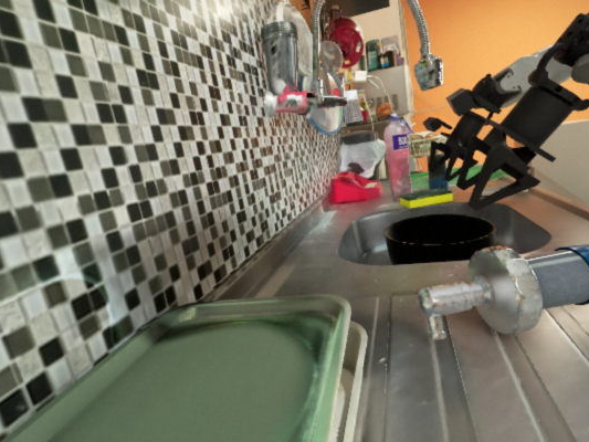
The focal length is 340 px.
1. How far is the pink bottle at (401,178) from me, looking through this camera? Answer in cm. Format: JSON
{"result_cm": 89.9}
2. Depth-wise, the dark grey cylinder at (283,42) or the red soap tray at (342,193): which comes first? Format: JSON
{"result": "dark grey cylinder"}
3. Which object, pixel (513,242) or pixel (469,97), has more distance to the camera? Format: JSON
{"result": "pixel (513,242)"}
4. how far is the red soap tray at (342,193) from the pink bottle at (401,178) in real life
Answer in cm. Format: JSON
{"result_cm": 22.1}
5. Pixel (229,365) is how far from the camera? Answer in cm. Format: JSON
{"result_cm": 25.3}
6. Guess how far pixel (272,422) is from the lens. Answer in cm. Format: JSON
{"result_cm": 19.1}
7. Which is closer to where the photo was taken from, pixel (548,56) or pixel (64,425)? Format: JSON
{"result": "pixel (64,425)"}
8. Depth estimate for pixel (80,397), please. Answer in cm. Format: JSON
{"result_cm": 23.8}
